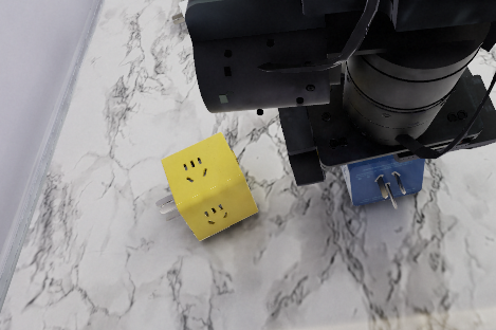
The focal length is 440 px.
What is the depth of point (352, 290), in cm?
33.3
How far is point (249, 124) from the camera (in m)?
0.47
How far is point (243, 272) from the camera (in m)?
0.36
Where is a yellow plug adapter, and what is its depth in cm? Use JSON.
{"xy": [208, 197], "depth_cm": 34.8}
